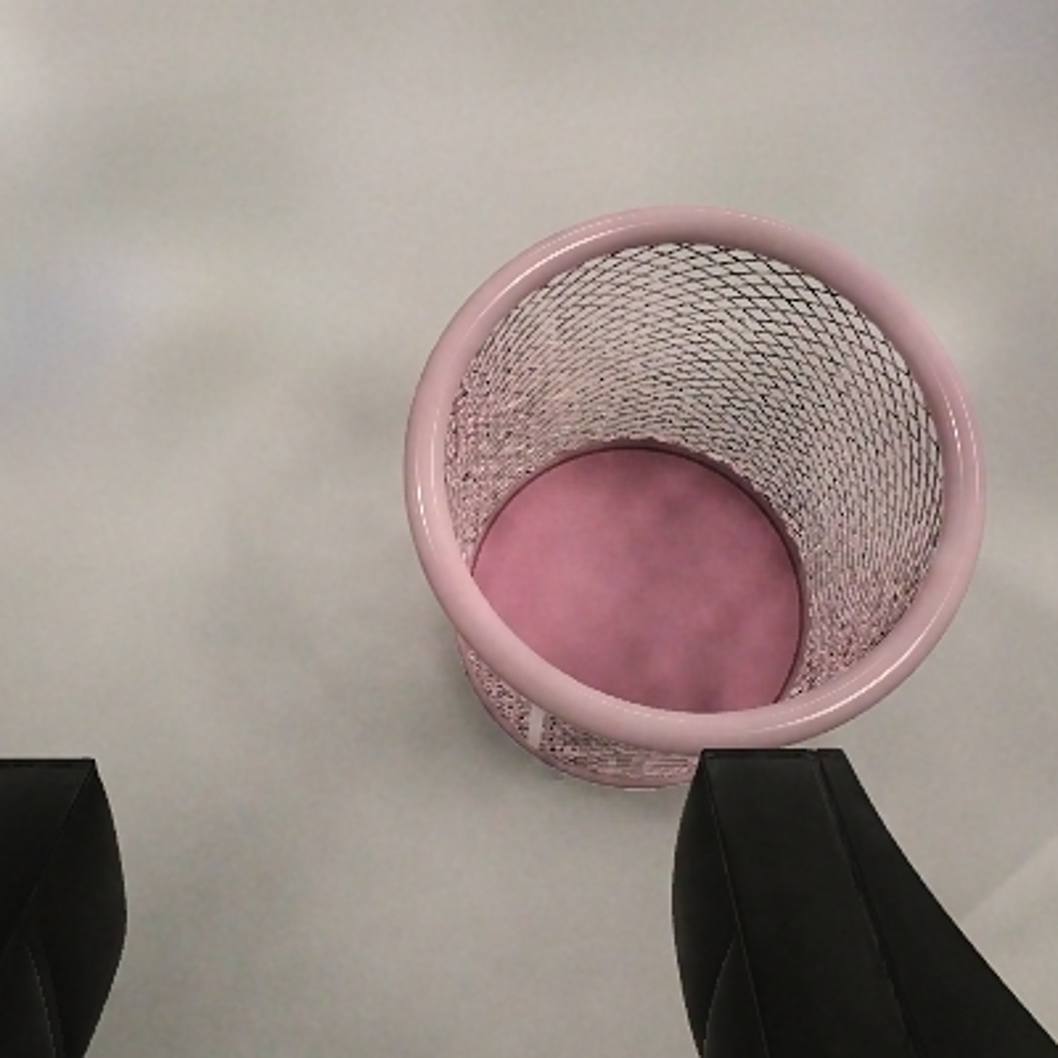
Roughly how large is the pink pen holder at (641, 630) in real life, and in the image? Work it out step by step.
Physical size ≈ 8.6 cm
Opposite edges: (429, 587), (959, 375)
Apparent size = √((959 − 429)² + (587 − 375)²) = 571 px
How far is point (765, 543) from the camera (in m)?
0.284
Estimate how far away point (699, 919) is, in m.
0.098
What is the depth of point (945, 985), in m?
0.085
